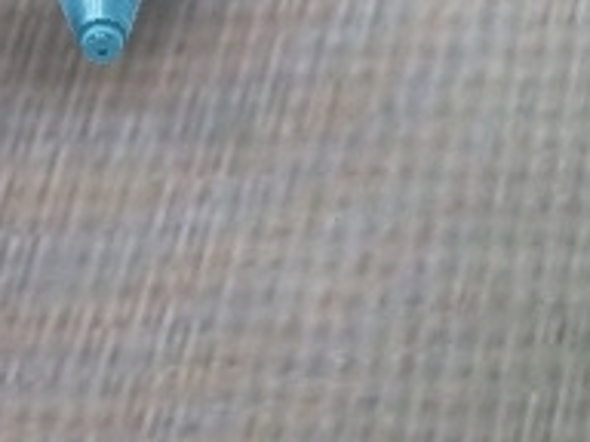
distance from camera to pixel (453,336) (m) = 1.28
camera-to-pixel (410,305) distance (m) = 1.29
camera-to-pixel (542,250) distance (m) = 1.29
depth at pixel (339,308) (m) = 1.29
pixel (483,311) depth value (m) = 1.28
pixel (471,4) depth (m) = 1.36
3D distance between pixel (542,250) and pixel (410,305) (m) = 0.04
